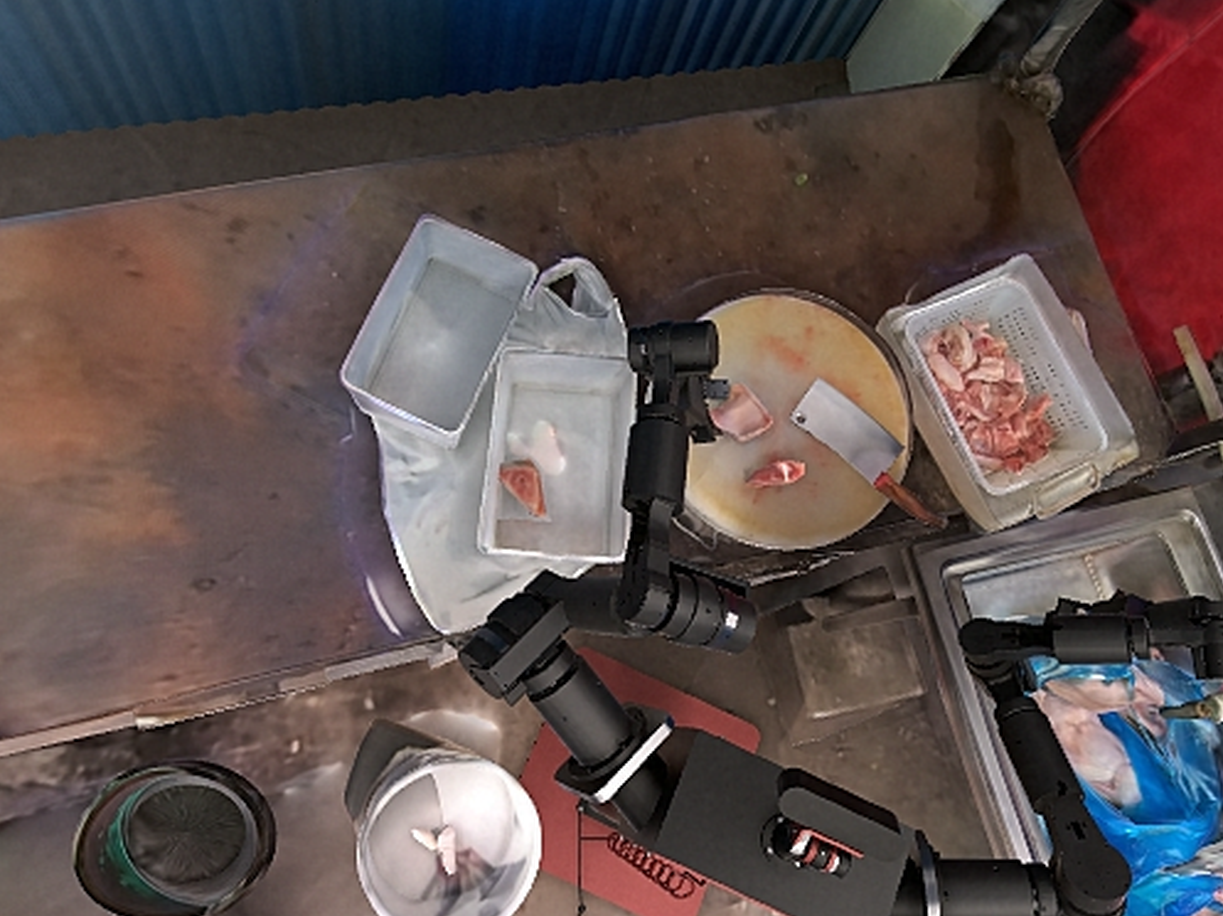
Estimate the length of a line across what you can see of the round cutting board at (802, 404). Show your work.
True size ≈ 41.2 cm
Edge pixels: (792, 548), (810, 300)
Size in pixels = √((810 - 792)² + (548 - 300)²) = 249 px
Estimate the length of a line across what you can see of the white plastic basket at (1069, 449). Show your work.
True size ≈ 33.2 cm
Edge pixels: (956, 298), (1050, 476)
Size in pixels = √((1050 - 956)² + (476 - 298)²) = 201 px
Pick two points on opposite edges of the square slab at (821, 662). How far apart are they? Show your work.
True size ≈ 33.1 cm
Edge pixels: (770, 681), (907, 632)
Size in pixels = √((907 - 770)² + (681 - 632)²) = 145 px
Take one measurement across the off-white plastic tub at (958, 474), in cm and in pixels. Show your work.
True size ≈ 40.7 cm
Edge pixels: (946, 290), (1070, 507)
Size in pixels = √((1070 - 946)² + (507 - 290)²) = 250 px
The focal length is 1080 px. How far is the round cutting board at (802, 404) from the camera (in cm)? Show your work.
Depth = focal length · true size / size in pixels = 1080 · 41.2 / 249 = 178.7 cm
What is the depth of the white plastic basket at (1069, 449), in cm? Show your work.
Depth = focal length · true size / size in pixels = 1080 · 33.2 / 201 = 178.4 cm
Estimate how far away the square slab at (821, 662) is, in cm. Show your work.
Depth = focal length · true size / size in pixels = 1080 · 33.1 / 145 = 246.5 cm
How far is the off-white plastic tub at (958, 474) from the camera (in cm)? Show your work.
Depth = focal length · true size / size in pixels = 1080 · 40.7 / 250 = 175.8 cm
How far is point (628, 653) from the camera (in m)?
2.526
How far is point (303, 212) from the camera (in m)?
1.842
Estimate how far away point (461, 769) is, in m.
2.216
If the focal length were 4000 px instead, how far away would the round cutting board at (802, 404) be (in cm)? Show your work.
Depth = focal length · true size / size in pixels = 4000 · 41.2 / 249 = 661.8 cm
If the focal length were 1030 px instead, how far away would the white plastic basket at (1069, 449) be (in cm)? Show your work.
Depth = focal length · true size / size in pixels = 1030 · 33.2 / 201 = 170.1 cm
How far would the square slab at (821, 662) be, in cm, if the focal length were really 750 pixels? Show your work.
Depth = focal length · true size / size in pixels = 750 · 33.1 / 145 = 171.2 cm
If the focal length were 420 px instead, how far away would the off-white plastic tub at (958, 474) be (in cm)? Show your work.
Depth = focal length · true size / size in pixels = 420 · 40.7 / 250 = 68.4 cm
